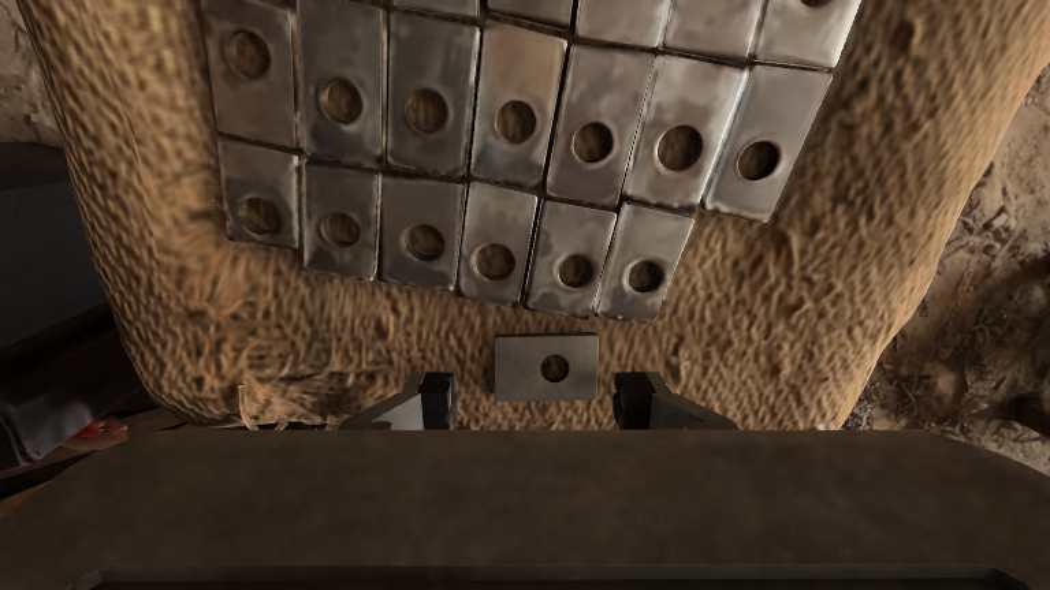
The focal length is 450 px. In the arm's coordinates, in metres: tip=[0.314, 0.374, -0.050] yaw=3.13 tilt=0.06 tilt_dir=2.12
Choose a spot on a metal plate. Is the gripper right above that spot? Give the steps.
Metal plate: pixel (527, 353)
Spot straight below the gripper: (534, 379)
Gap right in the picture ~ -0.003 m
Gap up in the picture ~ 0.010 m
Picture right, in the arm's axes = (cos(yaw), sin(yaw)) = (cos(3.13), sin(3.13)) = (-1.000, 0.012)
Picture up, in the arm's axes = (-sin(yaw), cos(yaw)) = (-0.012, -1.000)
Move = gap right * picture right + gap up * picture up = -0.003 * (-1.000, 0.012) + 0.010 * (-0.012, -1.000) = (0.003, -0.010) m
Goal = tip + move = (0.314, 0.374) + (0.003, -0.010) = (0.317, 0.364) m
Distance to move = sqrt(0.003**2 + (-0.010)**2) = 0.010 m
Lined up (within 0.02 m)? 0.010 < 0.02, so yes
